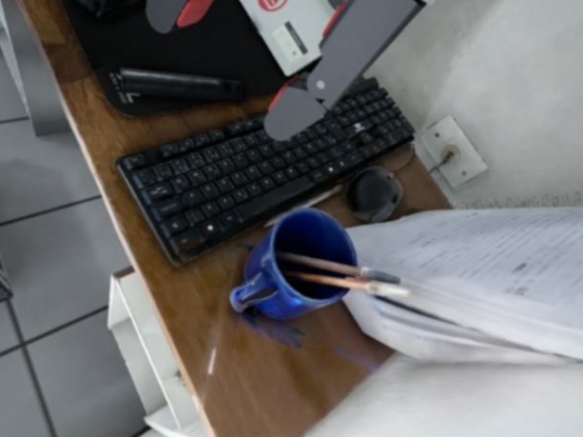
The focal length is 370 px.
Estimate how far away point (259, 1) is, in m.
0.560
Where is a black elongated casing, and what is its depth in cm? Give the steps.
Location: (207, 90)
Opposite edges: (120, 80), (242, 93)
Apparent span = √((242 - 120)² + (93 - 80)²) = 123 px
Physical span ≈ 14.1 cm
Distance from the camera = focal length · physical span / apparent span = 370 · 14.1 / 123 = 42.4 cm
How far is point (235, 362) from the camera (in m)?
0.341
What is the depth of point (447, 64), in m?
0.612
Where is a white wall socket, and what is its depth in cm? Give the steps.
Location: (436, 139)
Opposite edges: (435, 124), (471, 178)
Apparent span = √((471 - 435)² + (178 - 124)²) = 65 px
Physical span ≈ 11.3 cm
Distance from the camera = focal length · physical span / apparent span = 370 · 11.3 / 65 = 64.3 cm
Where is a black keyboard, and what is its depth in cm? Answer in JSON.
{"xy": [210, 174], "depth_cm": 39.3}
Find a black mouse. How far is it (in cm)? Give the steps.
Location: (373, 192)
Opposite edges: (351, 180), (395, 207)
Apparent span = √((395 - 351)² + (207 - 180)²) = 52 px
Physical span ≈ 6.8 cm
Distance from the camera = focal length · physical span / apparent span = 370 · 6.8 / 52 = 48.4 cm
